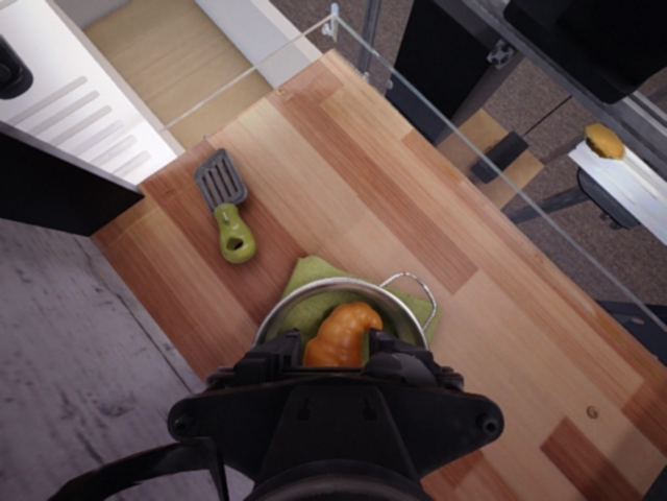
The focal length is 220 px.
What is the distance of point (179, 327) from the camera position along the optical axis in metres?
0.15

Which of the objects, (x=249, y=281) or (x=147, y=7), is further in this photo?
(x=147, y=7)

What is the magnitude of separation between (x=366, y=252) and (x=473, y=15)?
414mm

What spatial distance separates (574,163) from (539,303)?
100.5 cm

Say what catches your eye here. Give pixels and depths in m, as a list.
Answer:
- orange croissant (331, 340): 0.124 m
- silver metal pot (275, 320): 0.124 m

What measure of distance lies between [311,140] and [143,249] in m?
0.15

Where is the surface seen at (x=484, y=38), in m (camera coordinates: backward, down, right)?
(-0.311, -0.301, 0.213)

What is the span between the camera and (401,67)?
0.43m

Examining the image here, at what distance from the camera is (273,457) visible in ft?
0.13

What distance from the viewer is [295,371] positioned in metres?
0.09

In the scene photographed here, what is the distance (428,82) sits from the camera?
1.333 feet

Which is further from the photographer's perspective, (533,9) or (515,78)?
(515,78)

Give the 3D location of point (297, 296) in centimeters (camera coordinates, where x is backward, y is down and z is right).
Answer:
(-12.5, 2.6, -2.1)

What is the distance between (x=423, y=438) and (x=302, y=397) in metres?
0.04

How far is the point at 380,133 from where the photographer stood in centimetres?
18.2

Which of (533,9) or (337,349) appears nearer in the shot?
(337,349)

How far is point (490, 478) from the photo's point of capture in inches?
5.59

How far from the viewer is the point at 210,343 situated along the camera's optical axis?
0.492 feet
